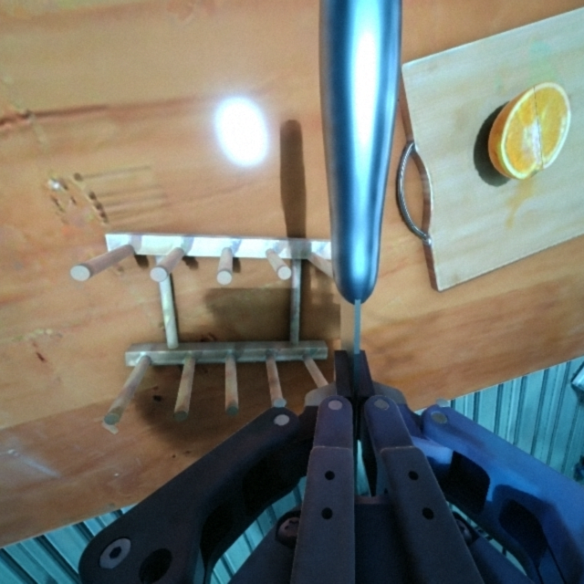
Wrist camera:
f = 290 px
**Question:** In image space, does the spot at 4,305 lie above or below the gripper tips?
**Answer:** In the picture, the spot at 4,305 is above the gripper tips.

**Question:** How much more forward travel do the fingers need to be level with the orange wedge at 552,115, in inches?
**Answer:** 7.2 in from the fingertips.

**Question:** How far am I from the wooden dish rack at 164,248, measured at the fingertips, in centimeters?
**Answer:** That's about 21.2 cm.

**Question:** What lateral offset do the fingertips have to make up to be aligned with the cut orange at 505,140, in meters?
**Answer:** Looks like 0.152 m right.

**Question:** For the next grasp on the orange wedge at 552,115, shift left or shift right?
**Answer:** Right, I think.

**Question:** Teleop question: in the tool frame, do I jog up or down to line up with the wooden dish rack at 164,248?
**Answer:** Move up.

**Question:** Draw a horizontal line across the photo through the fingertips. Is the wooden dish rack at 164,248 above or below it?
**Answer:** The wooden dish rack at 164,248 appears above the fingertips in the photo.

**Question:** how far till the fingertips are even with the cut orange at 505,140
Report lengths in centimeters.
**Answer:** Approx. 16.9 cm.

